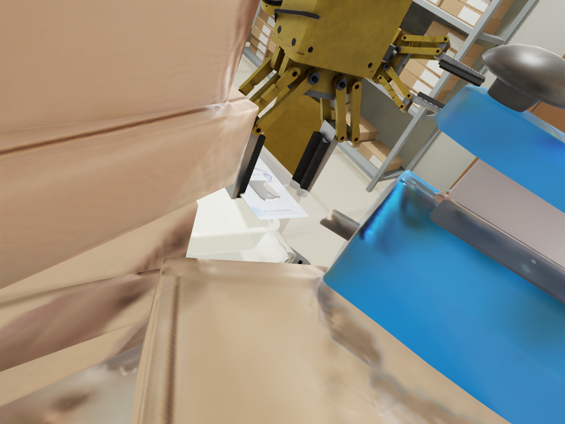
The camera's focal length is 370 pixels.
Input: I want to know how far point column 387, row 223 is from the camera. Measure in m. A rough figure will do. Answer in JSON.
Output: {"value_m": 0.22}
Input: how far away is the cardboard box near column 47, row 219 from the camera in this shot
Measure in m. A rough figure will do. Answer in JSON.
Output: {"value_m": 0.14}
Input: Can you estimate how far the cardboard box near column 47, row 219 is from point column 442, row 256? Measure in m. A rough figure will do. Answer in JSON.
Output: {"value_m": 0.20}
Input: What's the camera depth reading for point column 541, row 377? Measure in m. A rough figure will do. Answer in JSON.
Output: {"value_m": 0.20}
